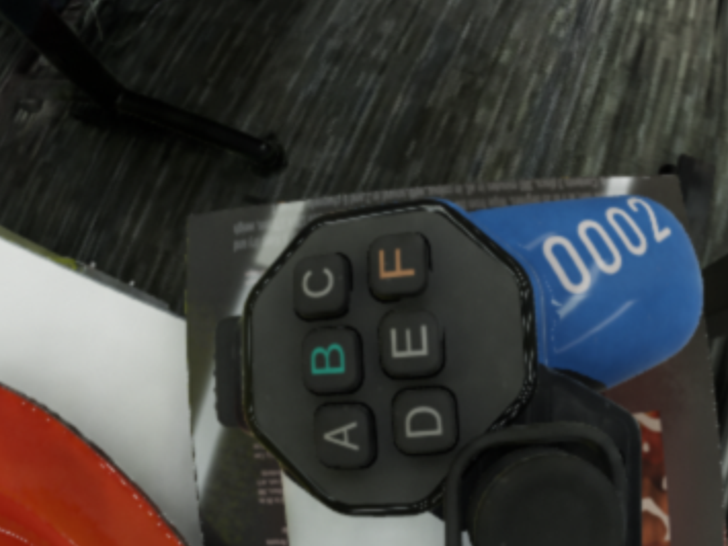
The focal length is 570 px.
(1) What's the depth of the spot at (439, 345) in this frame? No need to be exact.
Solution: 8 centimetres.
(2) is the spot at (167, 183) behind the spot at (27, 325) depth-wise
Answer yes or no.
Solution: Yes.
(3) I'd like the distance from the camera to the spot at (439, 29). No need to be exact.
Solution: 105 centimetres.
